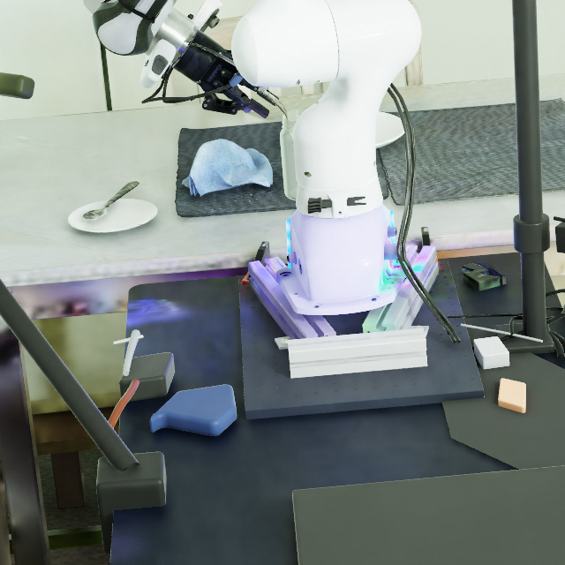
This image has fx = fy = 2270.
**Question:** Is the blue towel at (237, 162) more distant from the camera than 2 m?
**Answer:** Yes

**Question:** what's the real distance the flat blue block at (186, 406) to the small white plate at (123, 216)
Tell me briefly.
**Answer:** Roughly 0.7 m.

**Question:** Report the depth value at the small white plate at (123, 216). Tell me briefly.
**Answer:** About 3.5 m from the camera.

